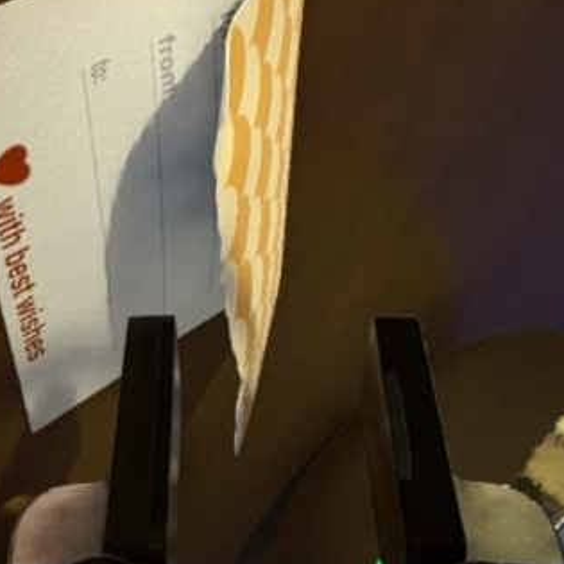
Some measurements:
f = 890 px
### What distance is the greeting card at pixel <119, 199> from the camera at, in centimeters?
Roughly 15.1 centimeters.

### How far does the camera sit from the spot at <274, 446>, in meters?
Roughly 0.272 meters.

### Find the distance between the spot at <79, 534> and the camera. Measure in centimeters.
Roughly 10.8 centimeters.

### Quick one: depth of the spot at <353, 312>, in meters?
Roughly 0.255 meters.

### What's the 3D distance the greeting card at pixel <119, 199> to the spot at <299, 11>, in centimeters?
Roughly 4.6 centimeters.

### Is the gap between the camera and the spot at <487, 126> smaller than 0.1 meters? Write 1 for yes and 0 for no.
0

